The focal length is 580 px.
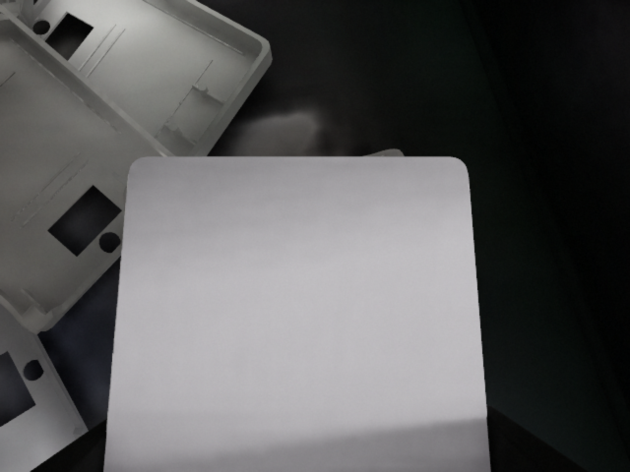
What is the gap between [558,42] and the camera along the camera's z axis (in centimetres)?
17.7

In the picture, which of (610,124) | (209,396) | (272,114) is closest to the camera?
(209,396)

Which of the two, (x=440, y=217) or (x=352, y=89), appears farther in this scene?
(x=352, y=89)

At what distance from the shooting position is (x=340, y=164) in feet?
0.373

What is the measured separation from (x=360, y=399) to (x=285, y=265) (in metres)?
0.028

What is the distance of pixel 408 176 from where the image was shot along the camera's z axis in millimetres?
113

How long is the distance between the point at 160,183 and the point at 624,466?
16.7 cm

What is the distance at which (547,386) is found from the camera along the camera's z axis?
18.7 centimetres

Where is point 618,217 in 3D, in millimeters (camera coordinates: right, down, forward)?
(89, -5, 168)

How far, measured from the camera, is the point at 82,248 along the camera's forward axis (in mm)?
198

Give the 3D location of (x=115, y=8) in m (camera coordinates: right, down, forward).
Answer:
(-0.073, -0.084, 0.211)

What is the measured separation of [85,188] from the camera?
0.605 ft

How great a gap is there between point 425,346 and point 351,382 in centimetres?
1.5

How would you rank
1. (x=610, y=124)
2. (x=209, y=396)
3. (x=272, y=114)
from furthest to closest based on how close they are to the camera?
(x=272, y=114), (x=610, y=124), (x=209, y=396)

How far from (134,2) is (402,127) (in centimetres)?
10.8

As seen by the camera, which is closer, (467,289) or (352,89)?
(467,289)

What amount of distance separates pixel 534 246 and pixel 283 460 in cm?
13.3

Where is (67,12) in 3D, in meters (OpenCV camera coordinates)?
(-0.091, -0.083, 0.212)

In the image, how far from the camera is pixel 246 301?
0.106 m

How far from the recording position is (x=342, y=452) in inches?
3.93

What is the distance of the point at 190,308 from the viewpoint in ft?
0.348

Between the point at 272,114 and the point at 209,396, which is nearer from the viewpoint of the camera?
the point at 209,396

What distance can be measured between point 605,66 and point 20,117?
0.179 m
